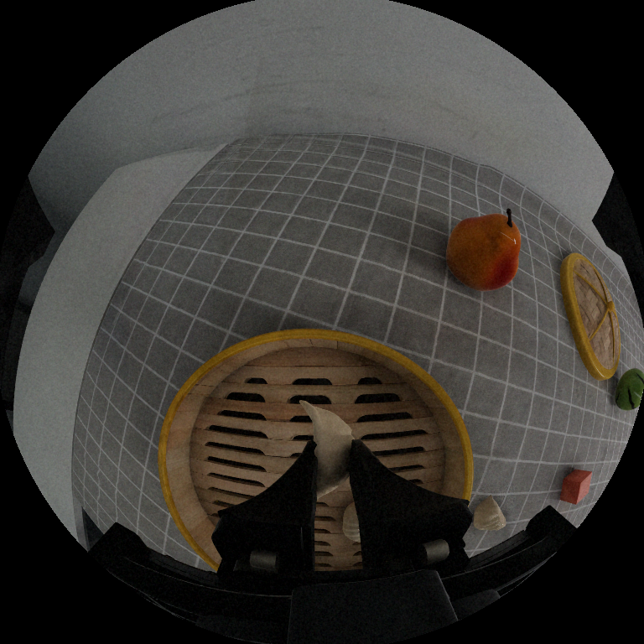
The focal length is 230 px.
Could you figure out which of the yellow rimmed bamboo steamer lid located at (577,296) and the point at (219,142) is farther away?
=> the point at (219,142)
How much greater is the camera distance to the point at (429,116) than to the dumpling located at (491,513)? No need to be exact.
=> 10 cm
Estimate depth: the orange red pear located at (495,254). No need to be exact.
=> 15 cm
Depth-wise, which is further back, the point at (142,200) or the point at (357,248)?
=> the point at (142,200)
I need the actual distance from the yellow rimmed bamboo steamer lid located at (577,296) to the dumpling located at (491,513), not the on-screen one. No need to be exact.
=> 31 cm
